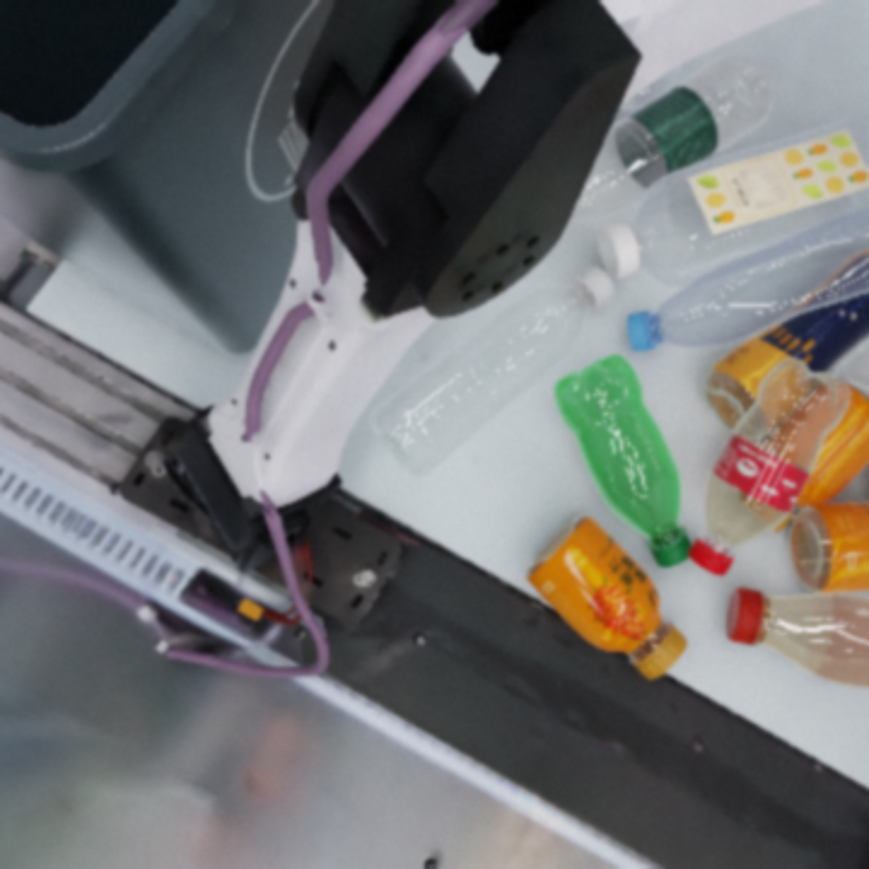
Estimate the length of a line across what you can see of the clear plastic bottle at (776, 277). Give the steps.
True size: about 5.9 cm
Endpoints: (765, 246), (791, 316)
Apparent size = sqrt((791 - 765)^2 + (316 - 246)^2) = 75 px
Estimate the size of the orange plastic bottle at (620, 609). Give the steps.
True size: about 10.7 cm
Endpoints: (551, 540), (660, 650)
Apparent size = sqrt((660 - 551)^2 + (650 - 540)^2) = 155 px
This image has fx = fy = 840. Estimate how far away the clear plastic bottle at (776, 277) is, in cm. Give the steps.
Distance = focal length * true size / apparent size = 840 * 5.9 / 75 = 66.1 cm
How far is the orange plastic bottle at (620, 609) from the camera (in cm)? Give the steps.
Distance = focal length * true size / apparent size = 840 * 10.7 / 155 = 58.0 cm
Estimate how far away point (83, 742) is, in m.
0.584
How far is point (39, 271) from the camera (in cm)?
67.1
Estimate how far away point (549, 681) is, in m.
0.618
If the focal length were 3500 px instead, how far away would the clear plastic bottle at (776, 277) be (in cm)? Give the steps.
Distance = focal length * true size / apparent size = 3500 * 5.9 / 75 = 275.3 cm
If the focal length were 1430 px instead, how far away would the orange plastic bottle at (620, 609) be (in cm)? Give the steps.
Distance = focal length * true size / apparent size = 1430 * 10.7 / 155 = 98.7 cm
